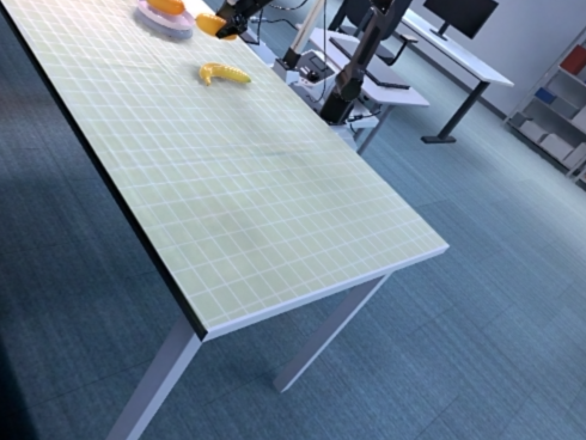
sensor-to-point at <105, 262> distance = 166 cm
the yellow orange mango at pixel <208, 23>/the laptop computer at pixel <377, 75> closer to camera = the yellow orange mango
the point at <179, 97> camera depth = 116 cm
